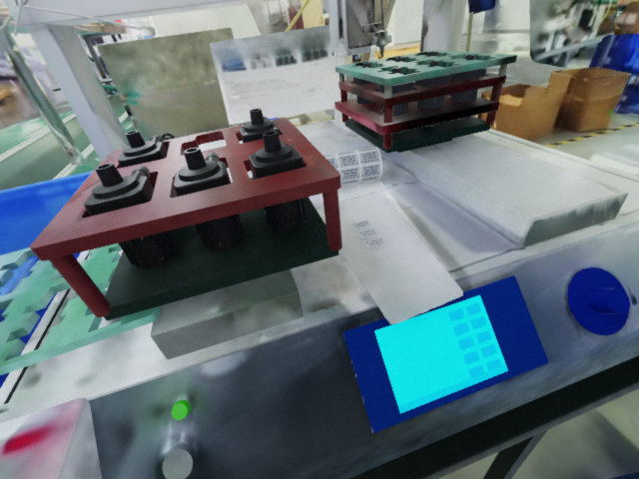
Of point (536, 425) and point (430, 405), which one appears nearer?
point (430, 405)

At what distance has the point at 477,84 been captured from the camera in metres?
0.42

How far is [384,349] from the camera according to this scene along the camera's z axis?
270mm

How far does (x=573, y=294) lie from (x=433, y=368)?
0.550 ft

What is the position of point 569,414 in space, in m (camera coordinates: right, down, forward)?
(0.271, 0.190, 0.327)

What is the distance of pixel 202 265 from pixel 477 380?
0.873ft

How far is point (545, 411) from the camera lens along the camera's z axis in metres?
0.33

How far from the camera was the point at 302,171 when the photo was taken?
0.752 ft

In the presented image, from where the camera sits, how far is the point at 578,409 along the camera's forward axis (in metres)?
0.33

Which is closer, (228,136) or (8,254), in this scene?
(228,136)

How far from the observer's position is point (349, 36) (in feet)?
1.78

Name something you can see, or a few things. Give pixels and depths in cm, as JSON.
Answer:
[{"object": "backing paper", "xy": [401, 287], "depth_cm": 28.6}, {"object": "green slotted plate", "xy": [452, 59], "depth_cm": 43.7}, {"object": "machine control panel", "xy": [499, 330], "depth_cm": 28.7}]

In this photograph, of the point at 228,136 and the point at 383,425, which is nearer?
the point at 383,425

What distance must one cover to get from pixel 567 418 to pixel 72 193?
85.0 centimetres

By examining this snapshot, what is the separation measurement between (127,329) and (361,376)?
0.20 m

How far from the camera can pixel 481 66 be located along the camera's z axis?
1.298 feet

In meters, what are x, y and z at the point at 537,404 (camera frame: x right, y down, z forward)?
(0.241, 0.183, 0.333)

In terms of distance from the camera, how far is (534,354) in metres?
0.29
